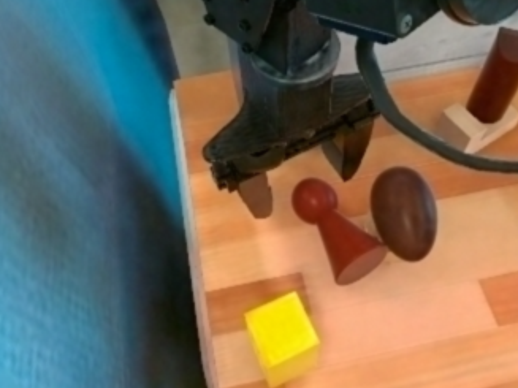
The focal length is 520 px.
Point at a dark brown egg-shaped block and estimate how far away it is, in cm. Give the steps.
Location: (393, 209)
Endpoints: (389, 166), (421, 261)
Size in pixels = sqrt((421 - 389)^2 + (261 - 166)^2) = 100 px
True size ≈ 6.0 cm
Distance = focal length * true size / size in pixels = 520 * 6.0 / 100 = 31.2 cm
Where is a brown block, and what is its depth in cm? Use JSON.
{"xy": [498, 97], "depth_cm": 34.9}
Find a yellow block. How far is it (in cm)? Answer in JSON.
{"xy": [289, 344], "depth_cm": 25.6}
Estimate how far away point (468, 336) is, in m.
0.312
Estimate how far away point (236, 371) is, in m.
0.308
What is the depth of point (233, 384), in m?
0.304
